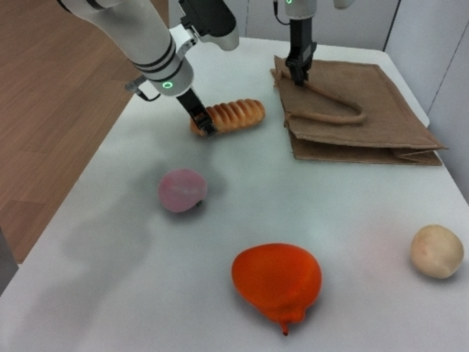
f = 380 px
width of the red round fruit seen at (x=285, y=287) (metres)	0.09
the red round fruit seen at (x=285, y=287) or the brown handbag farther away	brown handbag
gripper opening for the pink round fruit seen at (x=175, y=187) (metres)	0.06
